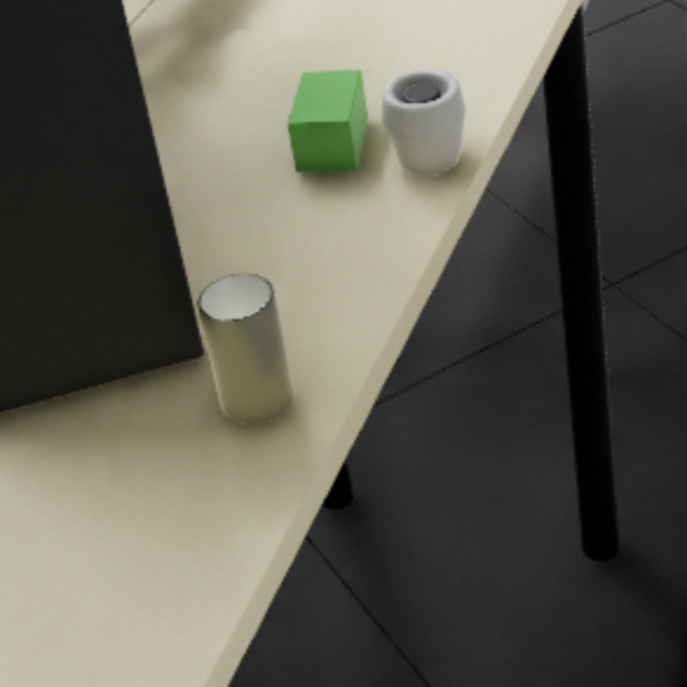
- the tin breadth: 49 mm.
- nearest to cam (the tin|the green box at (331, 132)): The tin.
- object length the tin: 99 mm.
